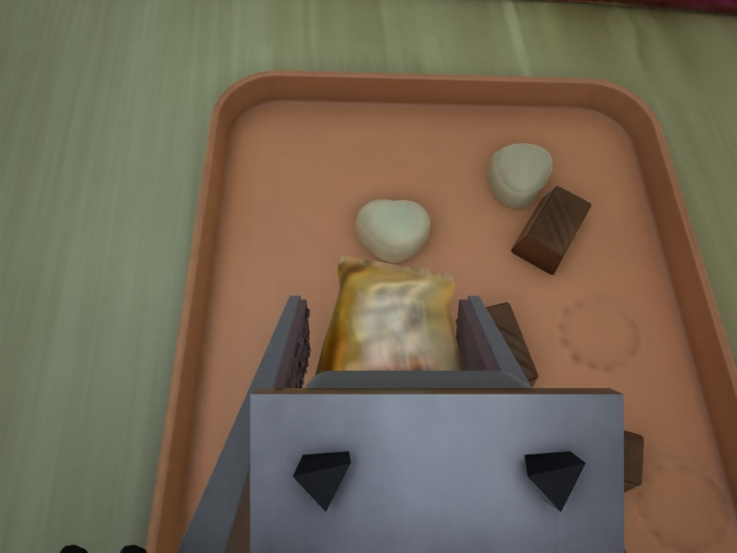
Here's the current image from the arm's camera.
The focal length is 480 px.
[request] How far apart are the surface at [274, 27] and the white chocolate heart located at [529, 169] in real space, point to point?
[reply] ~0.170 metres.
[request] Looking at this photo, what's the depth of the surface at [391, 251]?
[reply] ~0.212 metres.
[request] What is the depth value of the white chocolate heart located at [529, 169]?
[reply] ~0.227 metres.
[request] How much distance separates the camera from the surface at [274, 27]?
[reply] ~0.281 metres.
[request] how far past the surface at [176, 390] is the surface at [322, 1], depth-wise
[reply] ~0.111 metres.
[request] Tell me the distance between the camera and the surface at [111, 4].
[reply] ~0.284 metres.
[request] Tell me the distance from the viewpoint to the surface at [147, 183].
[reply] ~0.237 metres.
